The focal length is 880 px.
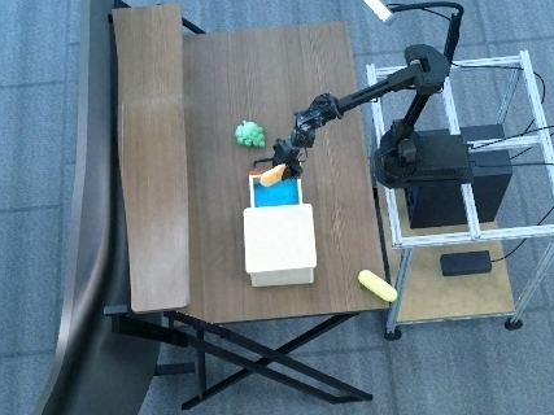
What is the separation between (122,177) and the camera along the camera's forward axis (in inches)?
77.70

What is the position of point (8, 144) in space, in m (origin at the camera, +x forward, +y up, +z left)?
(3.028, 0.216, 0.924)

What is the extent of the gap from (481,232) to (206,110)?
2.393 feet

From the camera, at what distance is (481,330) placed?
265.9cm

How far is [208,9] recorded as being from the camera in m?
3.259

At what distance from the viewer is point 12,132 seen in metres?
3.049

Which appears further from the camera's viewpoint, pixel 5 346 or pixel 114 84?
pixel 5 346

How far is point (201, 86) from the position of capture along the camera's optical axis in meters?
2.232

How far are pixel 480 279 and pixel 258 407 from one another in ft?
2.439

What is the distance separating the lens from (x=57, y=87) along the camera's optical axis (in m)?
3.128

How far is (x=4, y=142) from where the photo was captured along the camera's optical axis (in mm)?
3034

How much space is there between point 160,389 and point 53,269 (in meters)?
0.537

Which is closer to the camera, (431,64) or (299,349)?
(431,64)

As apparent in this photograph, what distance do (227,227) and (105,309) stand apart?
1.171 feet

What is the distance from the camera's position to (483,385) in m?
2.583

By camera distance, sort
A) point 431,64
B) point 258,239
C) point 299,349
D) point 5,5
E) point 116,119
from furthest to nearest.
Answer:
point 5,5 > point 299,349 > point 116,119 > point 258,239 > point 431,64

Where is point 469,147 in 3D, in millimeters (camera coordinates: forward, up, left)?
(2063, 141, -447)
